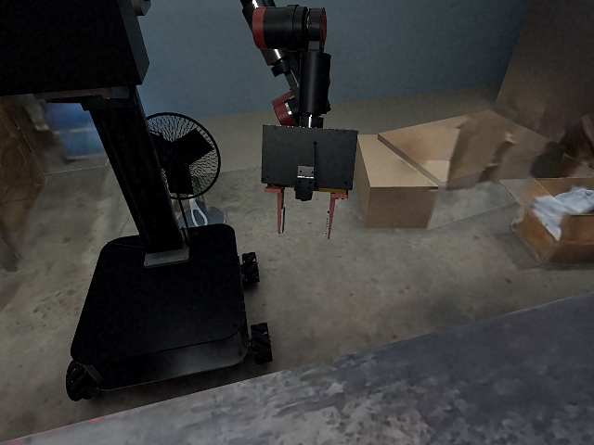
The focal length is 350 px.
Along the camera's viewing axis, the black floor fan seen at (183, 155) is 1.74 m out.
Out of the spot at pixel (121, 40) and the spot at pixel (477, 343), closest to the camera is the spot at pixel (477, 343).
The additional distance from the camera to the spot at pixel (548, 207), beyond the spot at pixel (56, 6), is 0.97 m.
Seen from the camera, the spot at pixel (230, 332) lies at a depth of 1.15 m.
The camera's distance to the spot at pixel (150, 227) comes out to 1.35 m.
